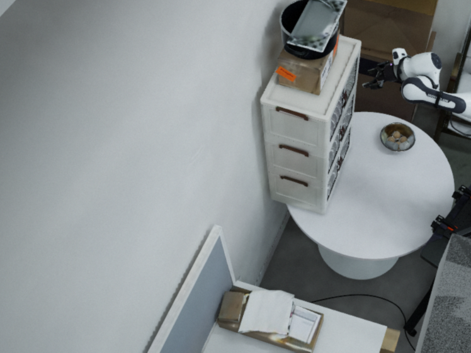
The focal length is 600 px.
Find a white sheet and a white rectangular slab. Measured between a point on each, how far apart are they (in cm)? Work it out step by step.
White sheet: pixel (258, 313), depth: about 268.5 cm
White rectangular slab: pixel (300, 318), depth: about 268.0 cm
Offset across the image: about 19.1 cm
Depth offset = 268.5 - 268.0 = 0.5 cm
Straight-line distance = sqrt(offset across the image^2 + depth offset^2) = sqrt(19.1^2 + 0.5^2) = 19.1 cm
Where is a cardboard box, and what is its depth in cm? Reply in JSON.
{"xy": [293, 68], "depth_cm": 239.6}
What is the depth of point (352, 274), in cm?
367.7
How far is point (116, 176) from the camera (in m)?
1.609
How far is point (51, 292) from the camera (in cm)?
146.9
